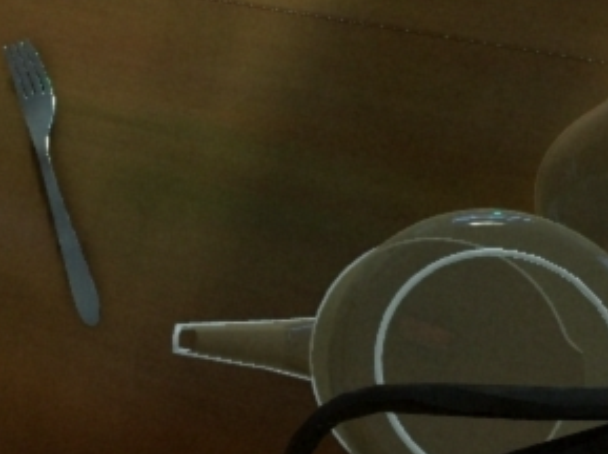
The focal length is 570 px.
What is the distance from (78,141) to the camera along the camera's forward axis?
33.8 cm

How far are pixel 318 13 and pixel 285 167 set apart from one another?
0.095 m

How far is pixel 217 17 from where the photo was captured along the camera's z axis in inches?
13.70

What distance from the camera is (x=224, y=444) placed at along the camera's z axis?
0.297 meters

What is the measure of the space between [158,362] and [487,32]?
0.846ft

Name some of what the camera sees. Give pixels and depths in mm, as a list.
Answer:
- fork (89, 299): 315 mm

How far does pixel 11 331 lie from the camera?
1.038ft

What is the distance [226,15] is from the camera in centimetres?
34.8

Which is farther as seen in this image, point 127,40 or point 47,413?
point 127,40

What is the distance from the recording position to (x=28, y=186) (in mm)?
334

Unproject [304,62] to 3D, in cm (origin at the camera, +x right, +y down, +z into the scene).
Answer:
(-0.1, -9.5, 33.8)

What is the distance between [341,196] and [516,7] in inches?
5.62

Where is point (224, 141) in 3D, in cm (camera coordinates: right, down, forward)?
(-4.7, -4.9, 33.1)

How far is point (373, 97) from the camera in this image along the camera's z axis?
331 mm

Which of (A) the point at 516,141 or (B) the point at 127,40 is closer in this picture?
(A) the point at 516,141

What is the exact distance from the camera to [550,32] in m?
0.332

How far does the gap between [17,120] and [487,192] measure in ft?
0.916
